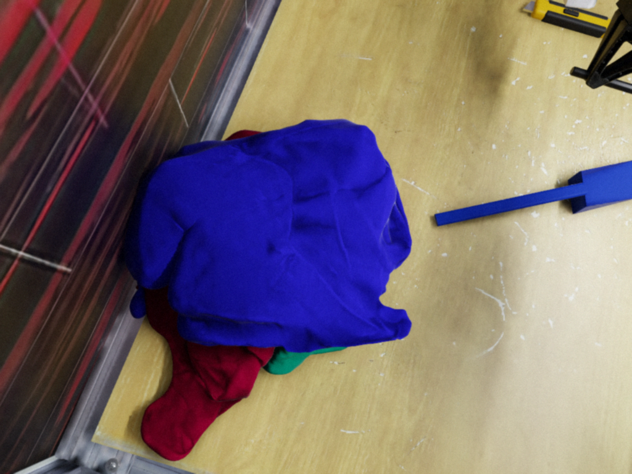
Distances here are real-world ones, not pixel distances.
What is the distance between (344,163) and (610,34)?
352mm

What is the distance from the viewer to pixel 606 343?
0.57 metres

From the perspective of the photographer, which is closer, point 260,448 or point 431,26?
point 260,448

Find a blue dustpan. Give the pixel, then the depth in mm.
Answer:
[592,194], 621 mm

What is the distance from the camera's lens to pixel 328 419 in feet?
1.73

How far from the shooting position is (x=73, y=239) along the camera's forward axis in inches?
15.56

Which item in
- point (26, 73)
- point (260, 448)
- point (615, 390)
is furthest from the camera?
point (615, 390)

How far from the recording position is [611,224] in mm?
615

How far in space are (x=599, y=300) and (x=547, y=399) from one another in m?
0.16

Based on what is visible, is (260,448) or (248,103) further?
(248,103)

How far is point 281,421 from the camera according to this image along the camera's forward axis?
0.52 meters

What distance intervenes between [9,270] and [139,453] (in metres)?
0.29

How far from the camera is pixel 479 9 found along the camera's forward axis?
0.70 meters

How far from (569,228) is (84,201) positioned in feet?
2.03

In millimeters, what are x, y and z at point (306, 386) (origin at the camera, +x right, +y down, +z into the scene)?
(-12, 189, 535)

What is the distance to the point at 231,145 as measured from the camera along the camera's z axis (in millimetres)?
485

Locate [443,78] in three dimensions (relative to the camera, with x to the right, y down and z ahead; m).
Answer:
(0.200, -0.249, 0.666)

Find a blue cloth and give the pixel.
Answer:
[210,231]

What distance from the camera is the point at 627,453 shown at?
1.750 ft
